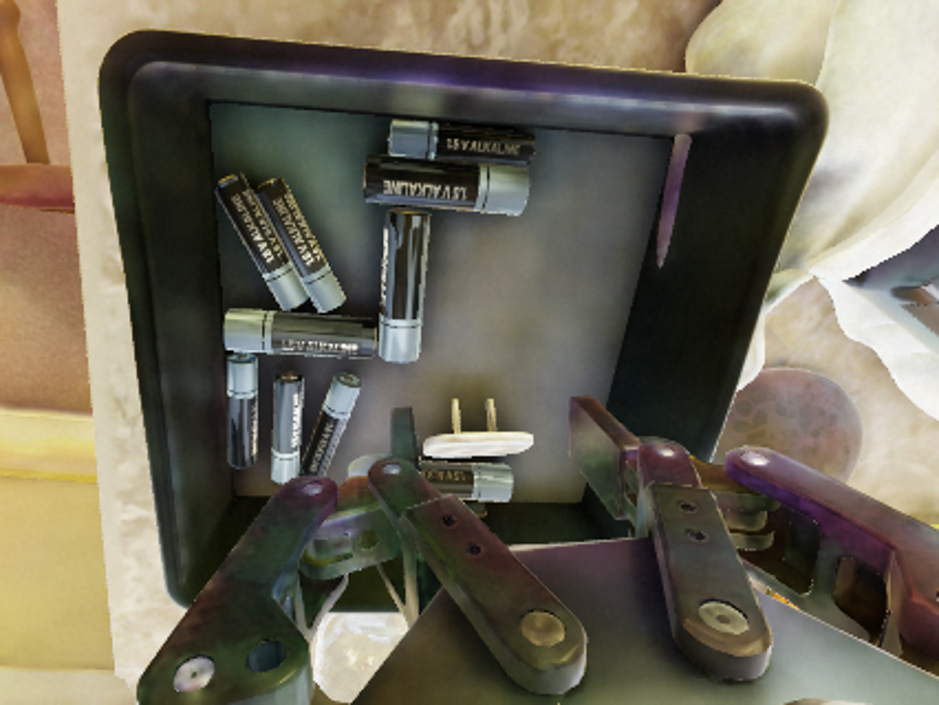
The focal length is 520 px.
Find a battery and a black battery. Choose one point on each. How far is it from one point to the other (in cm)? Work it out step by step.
Battery: at (263, 241), depth ≈ 16.1 cm
Black battery: at (406, 223), depth ≈ 15.7 cm
Difference in the image plane ≈ 4.5 cm
Depth difference = 16.1 - 15.7 = 0.4 cm
Total distance = sqrt(difference in the image plane^2 + depth difference^2) = sqrt(4.5^2 + 0.4^2) = 4.5 cm
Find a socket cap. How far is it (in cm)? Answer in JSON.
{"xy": [479, 443], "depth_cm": 17.5}
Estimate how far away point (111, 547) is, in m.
0.23
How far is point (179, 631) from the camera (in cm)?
8.0
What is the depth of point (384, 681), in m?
0.07
